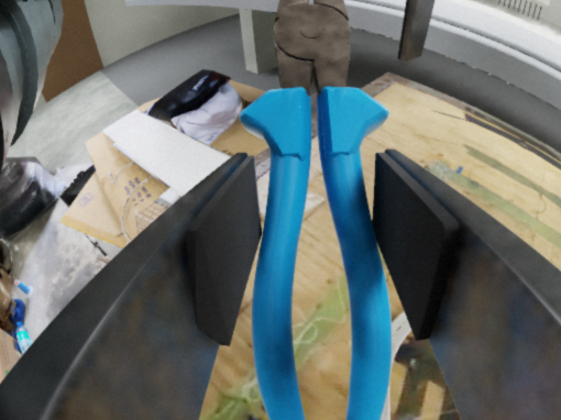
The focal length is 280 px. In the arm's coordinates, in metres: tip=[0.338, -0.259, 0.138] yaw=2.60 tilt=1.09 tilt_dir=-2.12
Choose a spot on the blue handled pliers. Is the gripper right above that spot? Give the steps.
Blue handled pliers: at (342, 119)
Going straight down, the gripper lands at: (317, 291)
Error right in the image ≈ 0.008 m
Error up in the image ≈ 0.015 m
Image right, in the arm's axes = (cos(yaw), sin(yaw)) = (cos(2.60), sin(2.60)) = (-0.857, 0.516)
Image up, in the arm's axes = (-sin(yaw), cos(yaw)) = (-0.516, -0.857)
Move = error right · image right + error up · image up = 0.008 · (-0.857, 0.516) + 0.015 · (-0.516, -0.857) = (-0.015, -0.009) m
Goal = tip + move = (0.338, -0.259) + (-0.015, -0.009) = (0.323, -0.268) m
Length of the move = √((-0.015)² + (-0.009)²) = 0.017 m
Lined up (within 0.02 m)? 0.017 < 0.02, so yes
